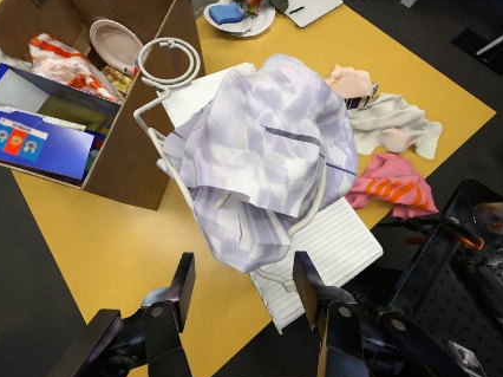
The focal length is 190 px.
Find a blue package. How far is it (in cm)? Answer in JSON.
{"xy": [61, 138], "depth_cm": 32.8}
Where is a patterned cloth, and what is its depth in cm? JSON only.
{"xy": [259, 122], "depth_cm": 14.4}
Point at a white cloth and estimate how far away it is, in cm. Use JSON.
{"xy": [378, 115], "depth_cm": 54.5}
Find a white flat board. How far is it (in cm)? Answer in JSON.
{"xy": [308, 1], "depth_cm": 71.5}
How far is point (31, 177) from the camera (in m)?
0.589
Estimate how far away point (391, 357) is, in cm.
7.6
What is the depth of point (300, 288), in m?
0.115
